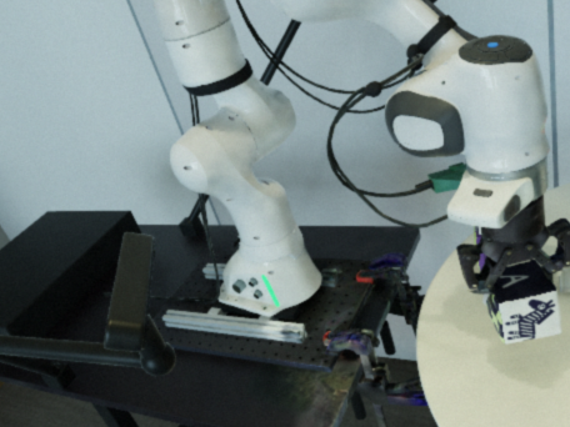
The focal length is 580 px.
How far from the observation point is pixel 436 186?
782 millimetres

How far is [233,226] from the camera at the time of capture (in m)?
1.544

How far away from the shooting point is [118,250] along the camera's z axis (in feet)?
5.113

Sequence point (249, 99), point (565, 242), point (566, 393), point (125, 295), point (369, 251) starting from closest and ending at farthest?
point (125, 295) → point (565, 242) → point (566, 393) → point (249, 99) → point (369, 251)

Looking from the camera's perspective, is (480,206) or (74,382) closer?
(480,206)

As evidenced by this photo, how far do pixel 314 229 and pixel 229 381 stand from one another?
1.619 feet

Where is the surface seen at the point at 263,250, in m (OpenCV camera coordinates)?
(-0.041, 0.070, 1.069)

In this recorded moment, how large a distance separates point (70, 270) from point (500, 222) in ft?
3.611

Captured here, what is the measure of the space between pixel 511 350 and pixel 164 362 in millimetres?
560

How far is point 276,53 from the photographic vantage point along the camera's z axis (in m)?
1.357

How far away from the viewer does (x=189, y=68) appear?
90.5 cm

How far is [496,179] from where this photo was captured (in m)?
0.668

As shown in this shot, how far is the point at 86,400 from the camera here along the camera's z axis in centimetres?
112.9

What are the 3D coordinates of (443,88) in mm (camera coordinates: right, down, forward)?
(175, -138, 661)

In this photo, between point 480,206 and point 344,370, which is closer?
point 480,206

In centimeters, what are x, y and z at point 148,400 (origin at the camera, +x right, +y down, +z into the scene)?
(-26.0, 35.4, 106.0)

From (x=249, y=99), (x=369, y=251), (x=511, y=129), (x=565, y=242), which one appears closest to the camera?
(x=511, y=129)

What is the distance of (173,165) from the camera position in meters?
0.955

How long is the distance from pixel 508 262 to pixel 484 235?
0.054 meters

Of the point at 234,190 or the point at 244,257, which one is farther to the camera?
the point at 244,257

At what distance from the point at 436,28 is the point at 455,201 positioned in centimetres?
23.1

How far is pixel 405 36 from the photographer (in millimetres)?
781

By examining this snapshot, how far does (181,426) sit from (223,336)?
1.232 meters
